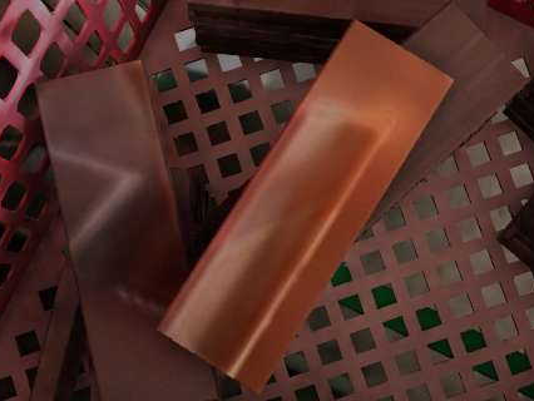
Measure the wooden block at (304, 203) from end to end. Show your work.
True size ~ 14.6 cm
Edge pixels: (206, 362), (403, 47)
Apparent size = sqrt((403 - 206)**2 + (362 - 47)**2) = 372 px
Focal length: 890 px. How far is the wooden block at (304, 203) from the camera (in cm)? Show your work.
Distance from the camera = focal length * true size / apparent size = 890 * 14.6 / 372 = 34.9 cm
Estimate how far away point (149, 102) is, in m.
0.378
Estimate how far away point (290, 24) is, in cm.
45.3
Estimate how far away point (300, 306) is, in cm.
34.4
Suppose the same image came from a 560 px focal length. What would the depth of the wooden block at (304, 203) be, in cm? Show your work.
Distance from the camera = focal length * true size / apparent size = 560 * 14.6 / 372 = 22.0 cm
